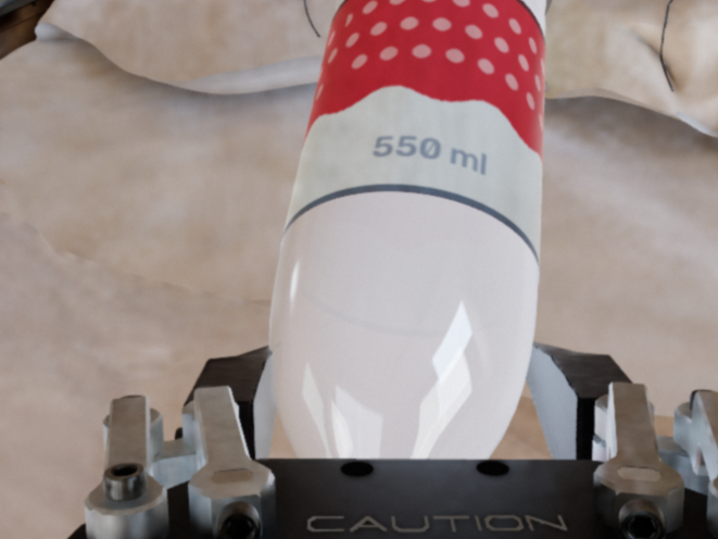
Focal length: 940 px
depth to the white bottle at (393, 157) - 211 millimetres.
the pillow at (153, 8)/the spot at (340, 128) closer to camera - The spot at (340, 128).
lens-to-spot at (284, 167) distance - 1159 millimetres.
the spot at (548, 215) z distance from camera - 962 millimetres.
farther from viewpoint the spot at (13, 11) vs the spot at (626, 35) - The spot at (13, 11).
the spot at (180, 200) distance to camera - 1147 millimetres.
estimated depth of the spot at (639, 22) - 1155 millimetres.
